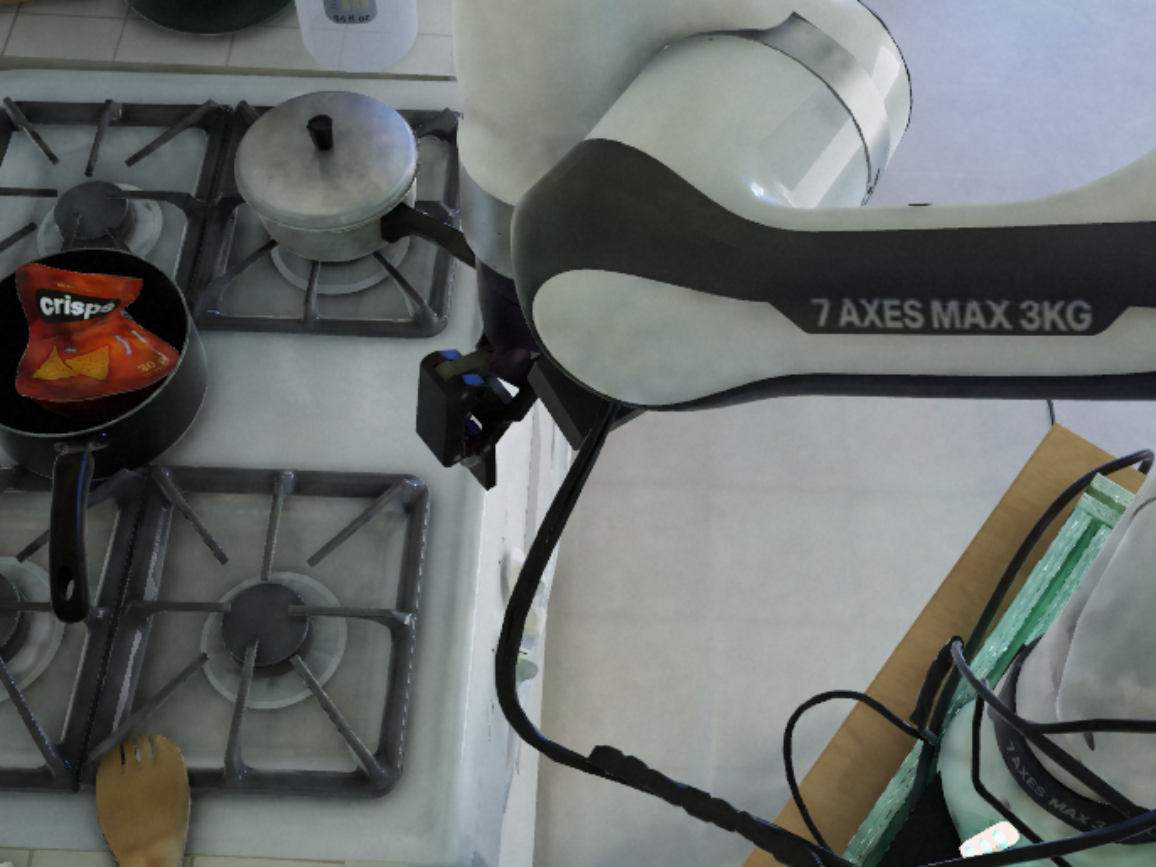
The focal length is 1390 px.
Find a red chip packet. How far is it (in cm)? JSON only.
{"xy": [78, 355], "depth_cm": 112.2}
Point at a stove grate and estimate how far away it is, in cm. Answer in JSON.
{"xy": [130, 628], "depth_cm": 107.0}
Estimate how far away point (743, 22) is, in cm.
48.6
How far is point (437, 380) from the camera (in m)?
0.656
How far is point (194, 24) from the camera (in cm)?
139.2
